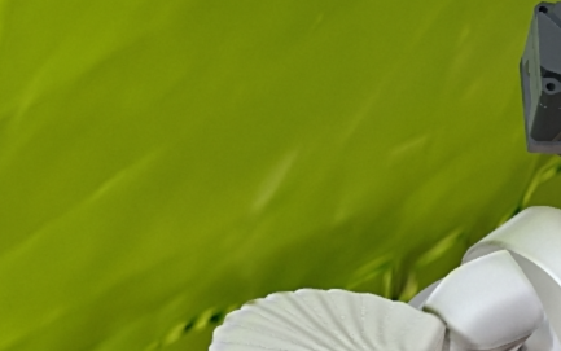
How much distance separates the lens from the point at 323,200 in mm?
753

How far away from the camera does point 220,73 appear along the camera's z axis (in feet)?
2.212

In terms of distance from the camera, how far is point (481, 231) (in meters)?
0.829

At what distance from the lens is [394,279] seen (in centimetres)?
80.3

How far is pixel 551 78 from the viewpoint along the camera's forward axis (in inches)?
20.76

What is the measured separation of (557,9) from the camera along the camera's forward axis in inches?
21.08

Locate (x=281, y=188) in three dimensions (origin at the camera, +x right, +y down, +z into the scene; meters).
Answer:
(0.000, 0.004, 0.735)

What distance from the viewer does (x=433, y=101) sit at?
0.771m

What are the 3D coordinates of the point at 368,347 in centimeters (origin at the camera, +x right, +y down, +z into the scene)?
(2.4, 4.8, 69.2)

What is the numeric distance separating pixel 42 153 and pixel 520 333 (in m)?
0.170

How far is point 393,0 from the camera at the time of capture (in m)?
0.717

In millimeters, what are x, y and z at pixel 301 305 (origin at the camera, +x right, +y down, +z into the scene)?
(6, 37, 707)

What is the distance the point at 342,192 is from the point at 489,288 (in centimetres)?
5.6

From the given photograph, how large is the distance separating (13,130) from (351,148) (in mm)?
157

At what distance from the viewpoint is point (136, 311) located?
711mm
